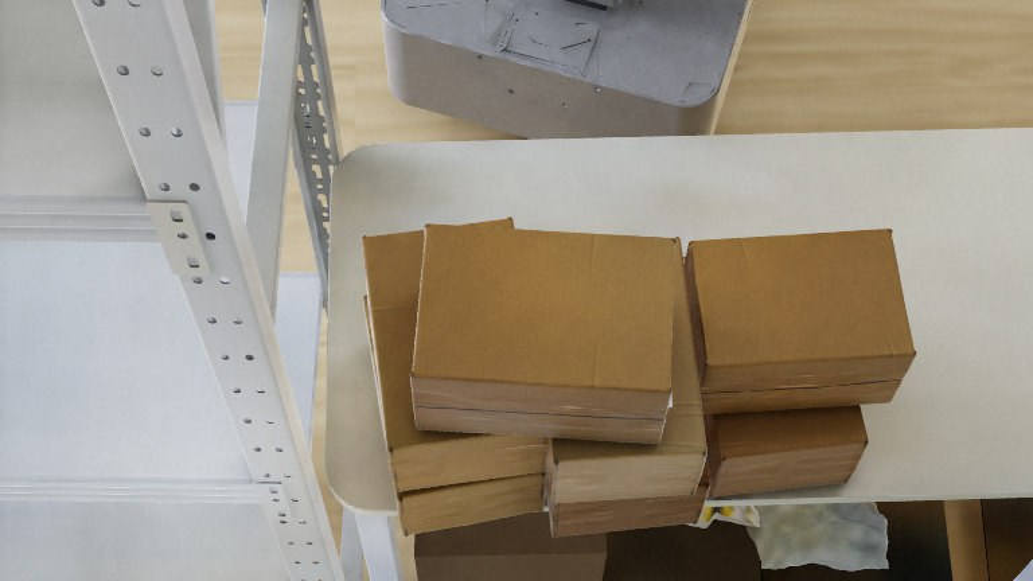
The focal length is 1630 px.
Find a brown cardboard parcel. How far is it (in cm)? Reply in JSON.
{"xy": [595, 336], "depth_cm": 121.1}
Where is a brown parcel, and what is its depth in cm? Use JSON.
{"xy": [794, 461], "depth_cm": 141.4}
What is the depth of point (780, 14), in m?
2.630
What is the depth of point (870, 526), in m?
1.909
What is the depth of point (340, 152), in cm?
164.7
